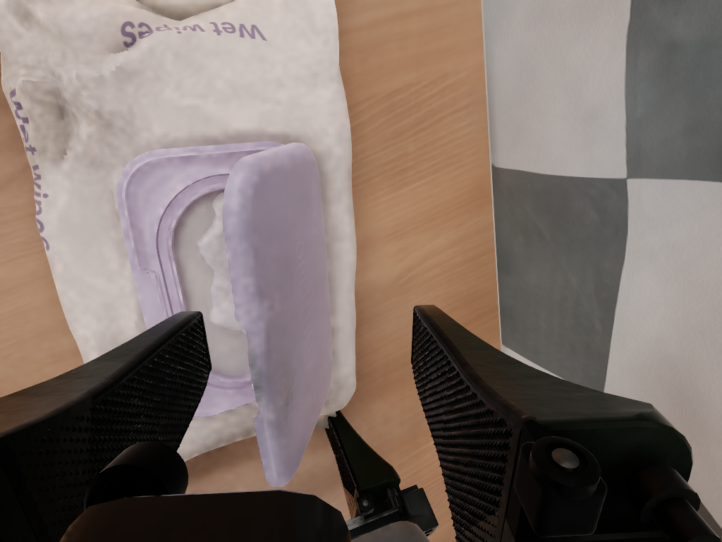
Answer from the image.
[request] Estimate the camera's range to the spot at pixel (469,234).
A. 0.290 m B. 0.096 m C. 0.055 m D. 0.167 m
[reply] A. 0.290 m
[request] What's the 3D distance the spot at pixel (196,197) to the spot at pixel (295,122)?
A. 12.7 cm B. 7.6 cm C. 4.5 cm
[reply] C. 4.5 cm
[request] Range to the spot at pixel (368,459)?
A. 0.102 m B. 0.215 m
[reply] B. 0.215 m
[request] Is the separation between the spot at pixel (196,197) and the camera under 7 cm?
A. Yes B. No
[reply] B. No
